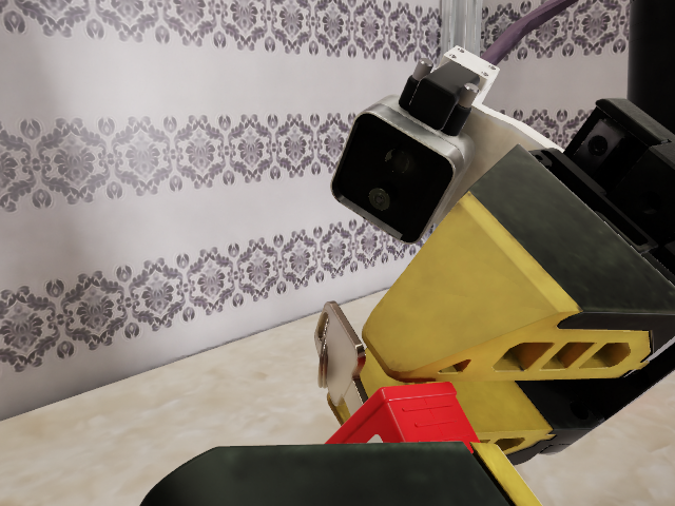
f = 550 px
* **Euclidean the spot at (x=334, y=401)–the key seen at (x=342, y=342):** 1.8 cm
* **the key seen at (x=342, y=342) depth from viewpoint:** 12.3 cm
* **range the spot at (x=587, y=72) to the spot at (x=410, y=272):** 65.4 cm
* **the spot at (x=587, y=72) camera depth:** 66.2 cm
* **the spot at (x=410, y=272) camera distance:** 11.8 cm
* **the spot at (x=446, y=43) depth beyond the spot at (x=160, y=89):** 23.9 cm
